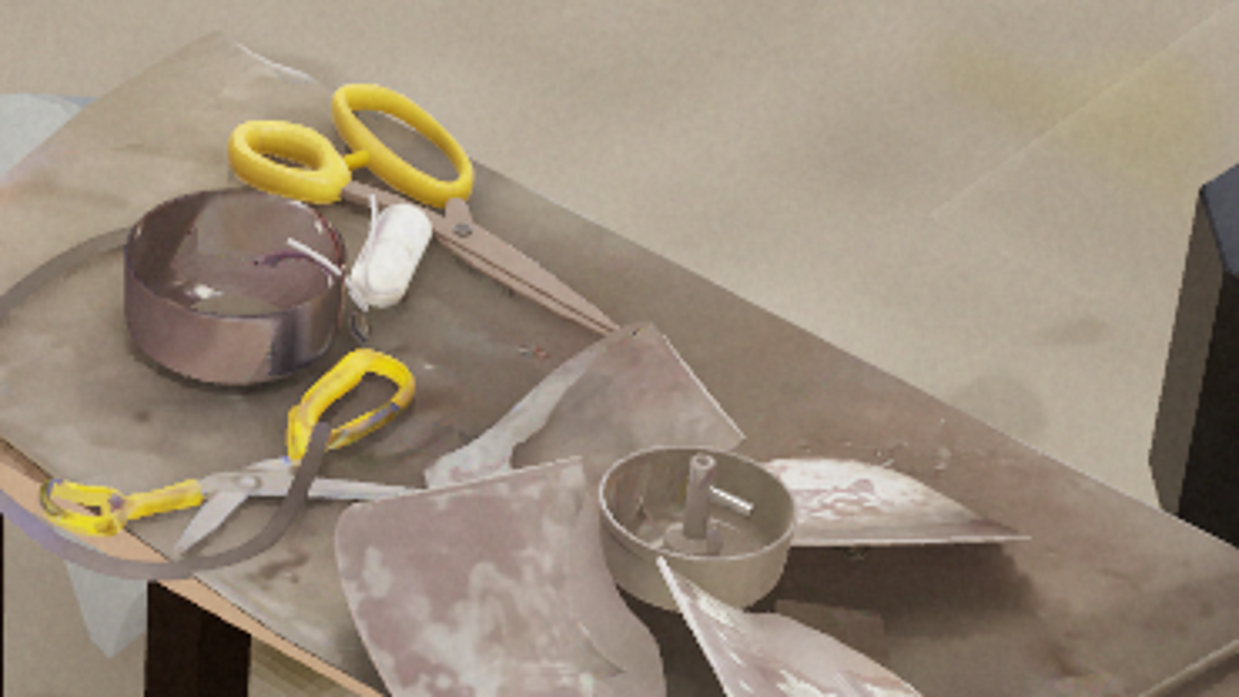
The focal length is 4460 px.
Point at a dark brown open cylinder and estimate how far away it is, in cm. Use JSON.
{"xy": [249, 259], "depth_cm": 217.7}
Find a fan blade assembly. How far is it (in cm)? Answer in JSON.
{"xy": [460, 574], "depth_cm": 193.1}
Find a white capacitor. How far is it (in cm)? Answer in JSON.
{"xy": [396, 236], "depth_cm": 216.5}
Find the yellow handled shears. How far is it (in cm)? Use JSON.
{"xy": [195, 490], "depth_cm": 201.6}
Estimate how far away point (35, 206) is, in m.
2.211
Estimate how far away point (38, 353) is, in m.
2.110
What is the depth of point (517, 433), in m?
2.058
